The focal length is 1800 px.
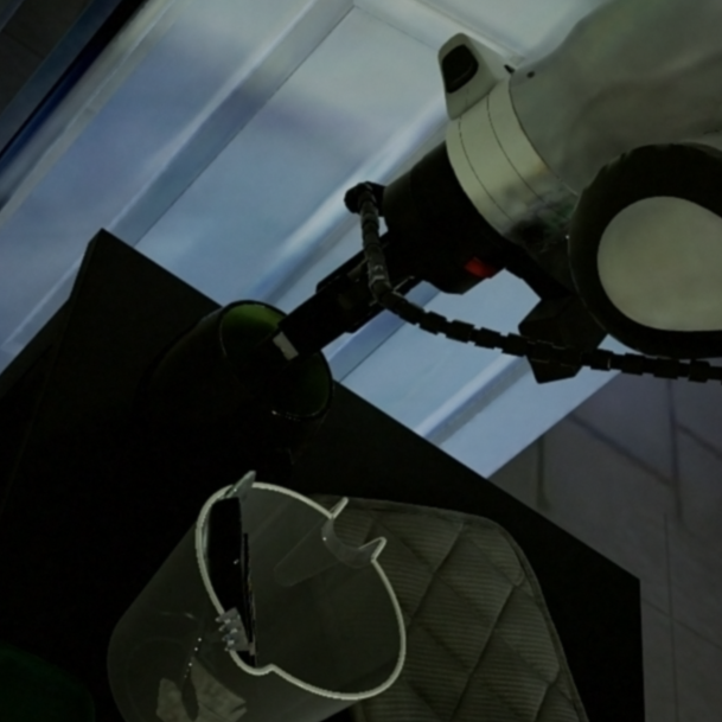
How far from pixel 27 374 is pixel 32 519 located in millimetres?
222

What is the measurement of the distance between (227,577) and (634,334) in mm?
240

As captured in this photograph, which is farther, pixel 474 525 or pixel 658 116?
pixel 474 525

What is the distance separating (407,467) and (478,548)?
8.1cm

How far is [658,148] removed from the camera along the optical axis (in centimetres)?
82.1

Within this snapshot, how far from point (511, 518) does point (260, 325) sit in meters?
0.31

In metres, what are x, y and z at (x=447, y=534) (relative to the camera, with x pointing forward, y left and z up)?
(1.234, -0.059, -0.119)

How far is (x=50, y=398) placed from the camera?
1.09 meters

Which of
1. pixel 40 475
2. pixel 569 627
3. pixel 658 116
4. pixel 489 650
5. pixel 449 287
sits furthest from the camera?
pixel 569 627

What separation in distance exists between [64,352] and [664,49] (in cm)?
44.0

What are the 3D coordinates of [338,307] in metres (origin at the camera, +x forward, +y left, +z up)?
(0.962, 0.012, 0.029)

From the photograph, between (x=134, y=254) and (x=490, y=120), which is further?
(x=134, y=254)

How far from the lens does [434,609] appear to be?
3.854 ft

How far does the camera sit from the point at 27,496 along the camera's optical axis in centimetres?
103.0

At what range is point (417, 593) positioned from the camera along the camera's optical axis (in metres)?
1.17

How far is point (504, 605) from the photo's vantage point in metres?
1.23

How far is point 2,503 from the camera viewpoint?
1022 mm

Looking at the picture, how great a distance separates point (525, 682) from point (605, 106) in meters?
0.45

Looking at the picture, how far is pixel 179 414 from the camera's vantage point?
105.3 cm

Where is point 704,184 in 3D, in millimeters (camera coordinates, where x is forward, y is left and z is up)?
(802, -153, 79)

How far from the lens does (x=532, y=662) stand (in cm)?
121.1

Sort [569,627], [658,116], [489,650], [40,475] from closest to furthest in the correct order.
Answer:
[658,116] → [40,475] → [489,650] → [569,627]

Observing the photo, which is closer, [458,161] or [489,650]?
[458,161]
